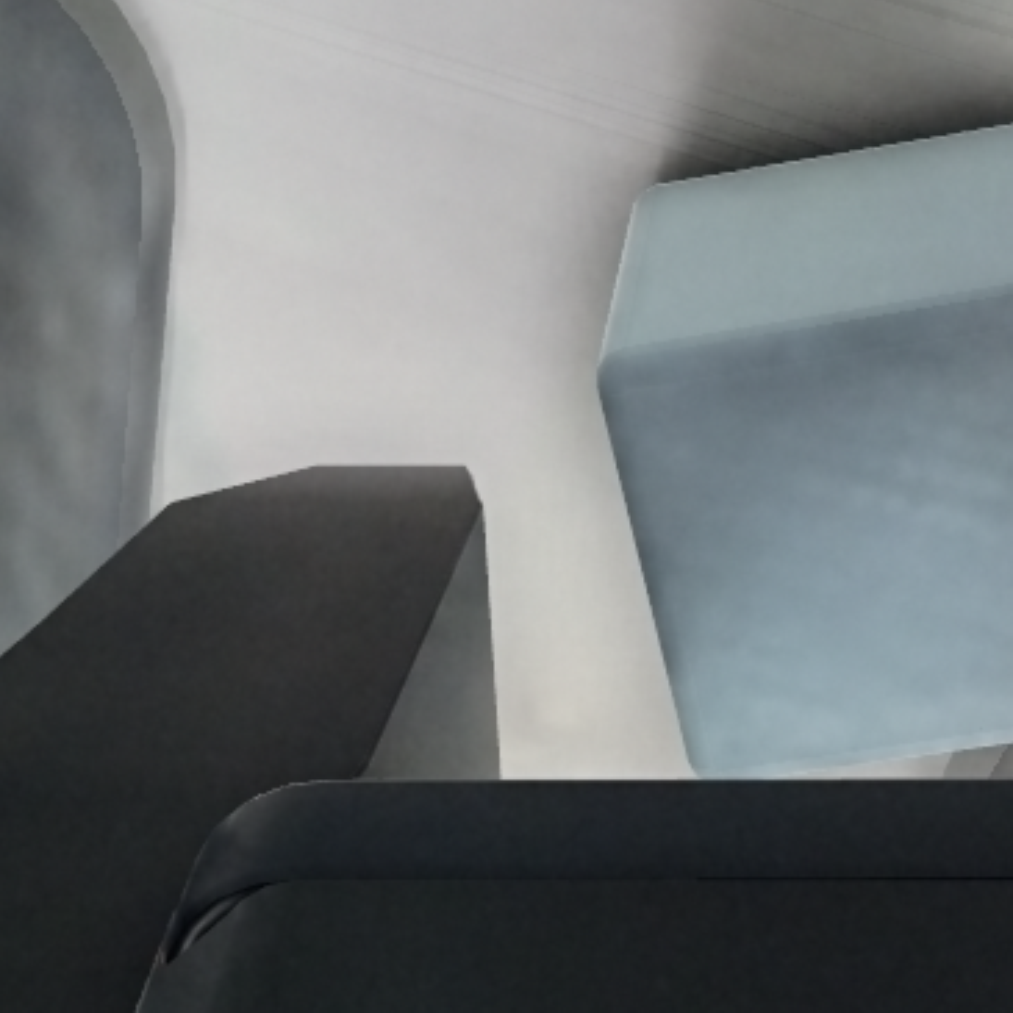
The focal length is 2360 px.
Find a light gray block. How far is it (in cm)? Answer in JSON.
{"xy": [820, 453], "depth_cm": 10.7}
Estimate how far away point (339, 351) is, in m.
0.132
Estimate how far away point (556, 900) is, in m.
0.032
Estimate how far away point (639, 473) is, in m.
0.107
